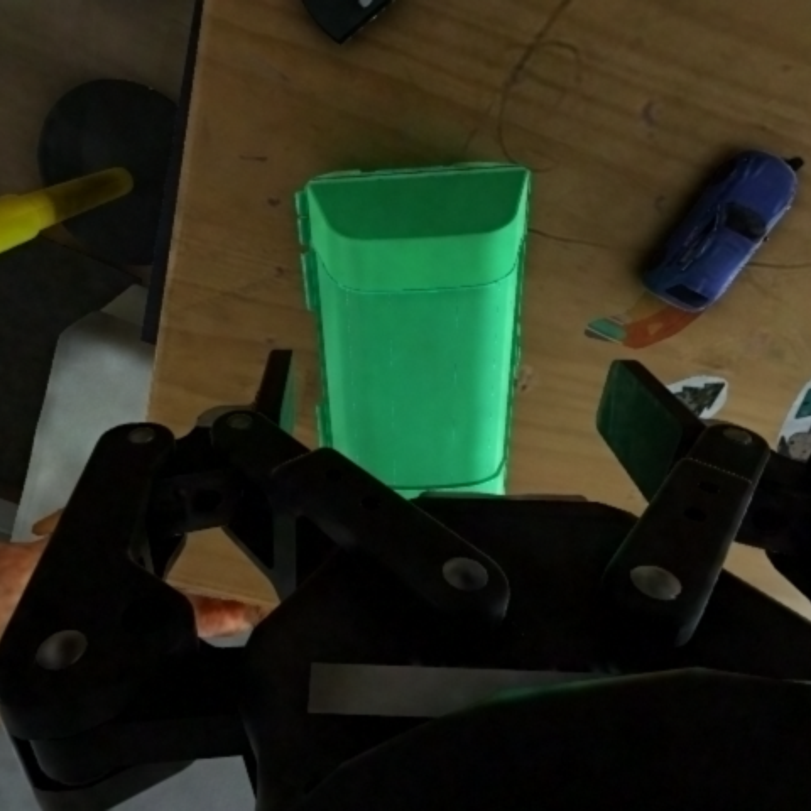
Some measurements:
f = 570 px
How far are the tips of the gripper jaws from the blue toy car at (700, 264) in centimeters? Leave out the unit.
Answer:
15.6
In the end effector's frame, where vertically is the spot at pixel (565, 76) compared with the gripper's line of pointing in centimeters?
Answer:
7.6 up
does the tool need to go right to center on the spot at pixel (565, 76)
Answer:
Yes.
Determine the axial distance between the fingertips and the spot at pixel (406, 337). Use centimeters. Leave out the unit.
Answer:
2.2
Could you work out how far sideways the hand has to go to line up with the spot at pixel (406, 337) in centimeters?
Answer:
0.9 to the left
